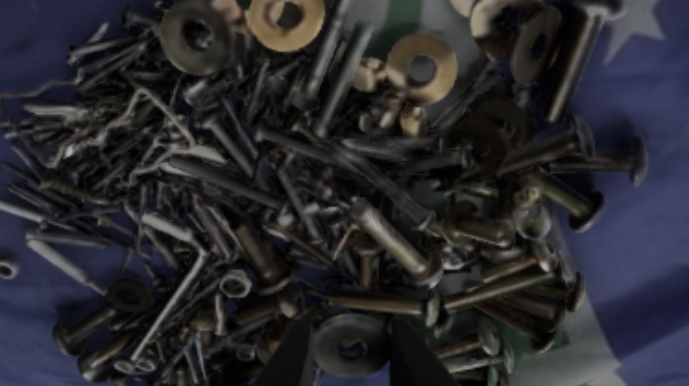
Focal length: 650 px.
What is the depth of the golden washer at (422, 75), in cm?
14.2
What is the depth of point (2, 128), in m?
0.164
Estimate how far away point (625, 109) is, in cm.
16.1
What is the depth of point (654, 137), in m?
0.166
